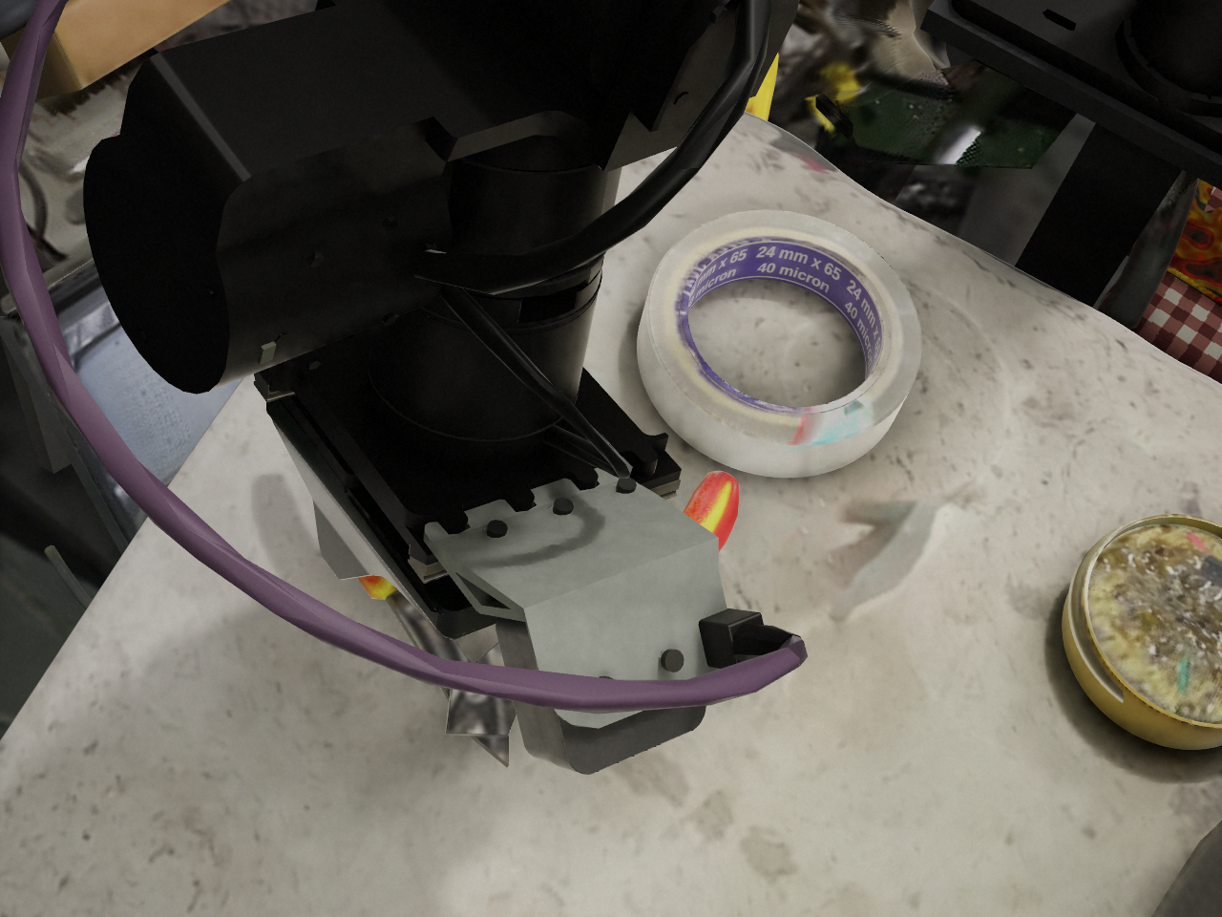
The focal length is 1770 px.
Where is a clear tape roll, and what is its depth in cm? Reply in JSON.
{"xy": [762, 436], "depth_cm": 61.9}
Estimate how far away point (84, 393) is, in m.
0.337
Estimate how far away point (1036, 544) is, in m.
0.643
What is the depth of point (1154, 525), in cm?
62.8
